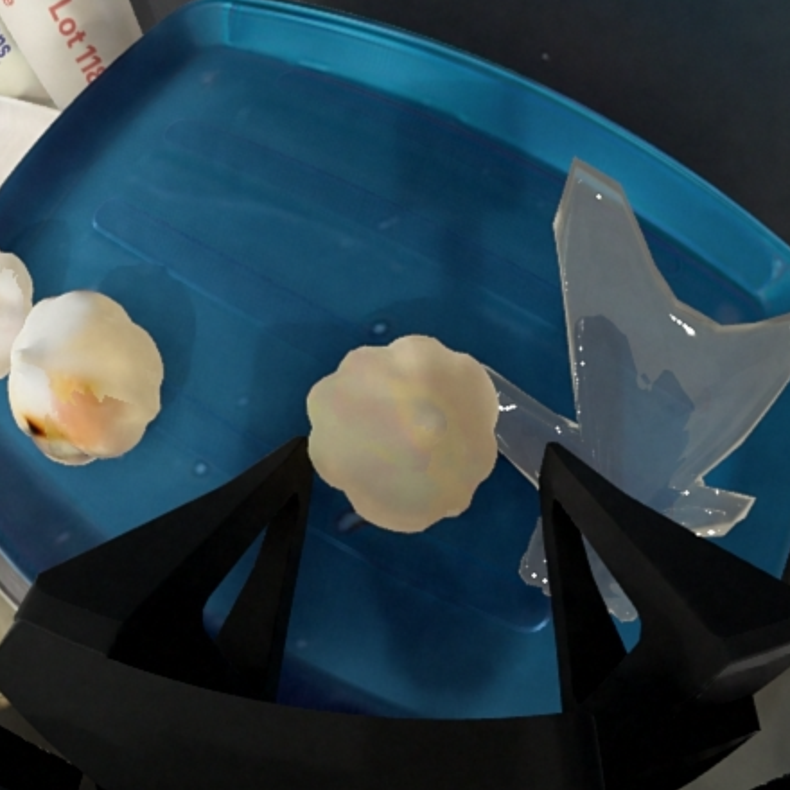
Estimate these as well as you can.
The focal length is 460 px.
Input: How would the gripper need to translate, in its own coordinates, for its tips to touch pixel [266, 182]? Answer in a sentence.
Output: Expressed in the hand's own frame, the displacement to pixel [266, 182] is 5.6 cm left, 6.1 cm up and 6.5 cm forward.
Input: How would the gripper need to translate, in its own coordinates, for its tips to touch pixel [772, 35]? Answer in a sentence.
Output: Expressed in the hand's own frame, the displacement to pixel [772, 35] is 13.9 cm right, 13.8 cm up and 7.9 cm forward.
Input: How would the gripper need to translate, in its own coordinates, for its tips to touch pixel [388, 2]? Answer in a sentence.
Output: Expressed in the hand's own frame, the displacement to pixel [388, 2] is 2.2 cm left, 14.7 cm up and 16.3 cm forward.
